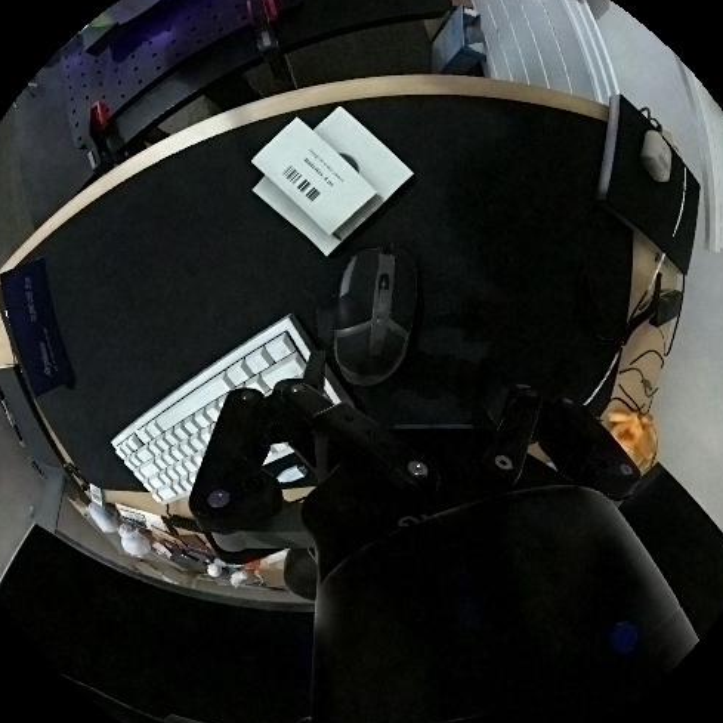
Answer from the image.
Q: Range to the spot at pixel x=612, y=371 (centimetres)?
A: 31.1 cm
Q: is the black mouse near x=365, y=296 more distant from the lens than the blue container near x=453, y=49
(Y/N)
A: N
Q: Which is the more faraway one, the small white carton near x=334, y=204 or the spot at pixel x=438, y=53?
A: The spot at pixel x=438, y=53
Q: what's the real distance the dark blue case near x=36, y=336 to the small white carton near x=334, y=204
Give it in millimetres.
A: 395 mm
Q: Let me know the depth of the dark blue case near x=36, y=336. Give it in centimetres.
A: 21.5 cm
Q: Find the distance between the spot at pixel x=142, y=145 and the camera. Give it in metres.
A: 0.242 m
